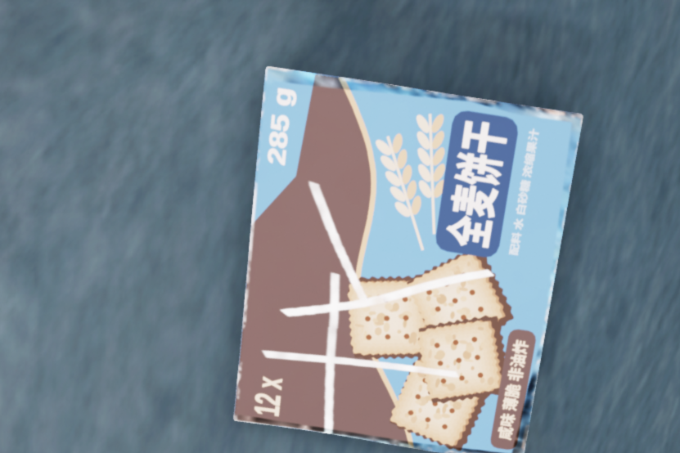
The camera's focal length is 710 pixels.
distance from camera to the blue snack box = 33.1 centimeters.
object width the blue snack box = 14.2 centimeters.
